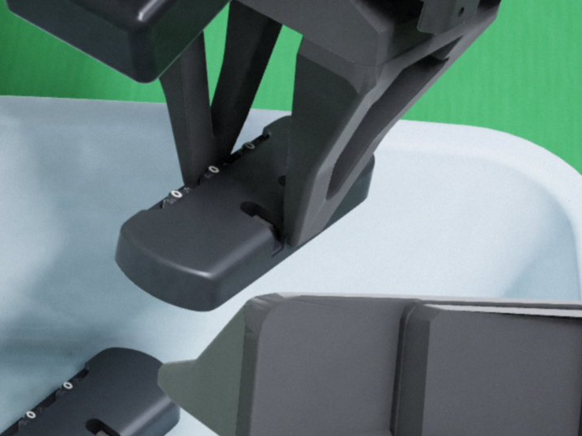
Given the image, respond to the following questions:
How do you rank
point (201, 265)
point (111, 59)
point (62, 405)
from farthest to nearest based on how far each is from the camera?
point (62, 405) > point (201, 265) > point (111, 59)

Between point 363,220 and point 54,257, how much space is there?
9.6 centimetres

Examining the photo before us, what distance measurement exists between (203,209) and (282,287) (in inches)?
5.28

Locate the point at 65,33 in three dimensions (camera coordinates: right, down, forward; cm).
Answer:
(-4.8, -4.0, 52.0)

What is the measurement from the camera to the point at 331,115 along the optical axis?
583mm

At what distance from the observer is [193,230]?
2.029 feet

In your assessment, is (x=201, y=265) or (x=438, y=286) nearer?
(x=201, y=265)

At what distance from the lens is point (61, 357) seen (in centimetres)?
76.2

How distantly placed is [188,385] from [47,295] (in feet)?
1.330

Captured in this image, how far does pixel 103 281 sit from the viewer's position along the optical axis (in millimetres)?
753

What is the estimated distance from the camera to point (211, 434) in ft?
2.451

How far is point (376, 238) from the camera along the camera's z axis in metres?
0.747

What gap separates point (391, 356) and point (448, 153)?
41.2 cm

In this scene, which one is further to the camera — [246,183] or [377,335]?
[246,183]

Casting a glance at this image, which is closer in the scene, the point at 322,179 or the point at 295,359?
the point at 295,359

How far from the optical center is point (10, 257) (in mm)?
746

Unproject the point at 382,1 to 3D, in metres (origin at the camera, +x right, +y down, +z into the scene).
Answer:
(0.022, -0.051, 0.573)

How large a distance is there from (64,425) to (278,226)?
0.424ft

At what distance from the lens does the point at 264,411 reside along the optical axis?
1.020ft

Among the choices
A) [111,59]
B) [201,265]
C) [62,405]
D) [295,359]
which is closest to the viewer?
[295,359]

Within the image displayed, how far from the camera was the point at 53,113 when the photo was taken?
72.3 centimetres

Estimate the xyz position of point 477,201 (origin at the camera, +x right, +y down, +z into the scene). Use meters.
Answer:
(0.056, -0.005, 0.738)
